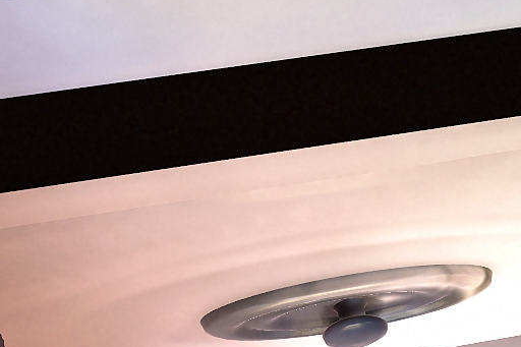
Measured at the fingertips, my distance to the surface at 416,273 is 19.1 centimeters.
Projected onto the approach axis, the distance from the fingertips to the surface at 304,234 comes to 13.1 centimeters.
The off-center distance of the surface at 304,234 from the gripper centerline is 0.7 centimeters to the left.
